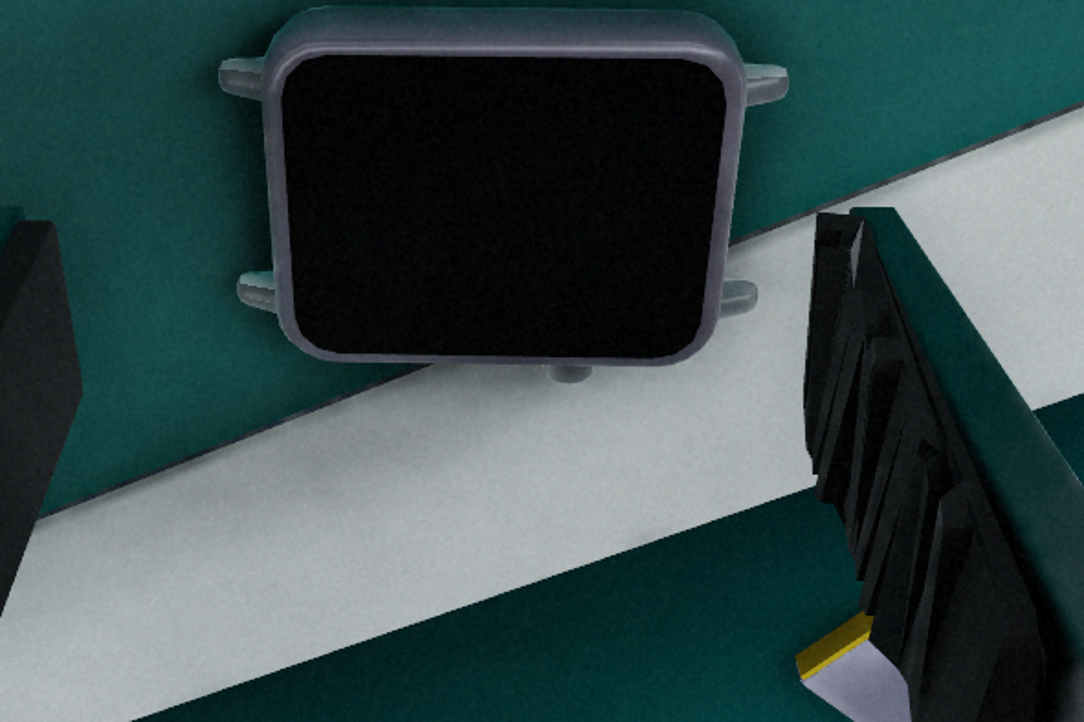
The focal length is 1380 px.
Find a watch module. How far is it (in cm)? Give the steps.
Position in the image: (527, 193)
Edges: (267, 192), (733, 198)
Apparent span = √((733 - 267)² + (198 - 192)²) = 466 px
Real span ≈ 4.7 cm
Distance = focal length · real span / apparent span = 1380 · 4.7 / 466 = 13.9 cm
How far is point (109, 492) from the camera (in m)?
0.173
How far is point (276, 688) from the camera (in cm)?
19.5
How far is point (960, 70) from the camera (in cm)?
14.3
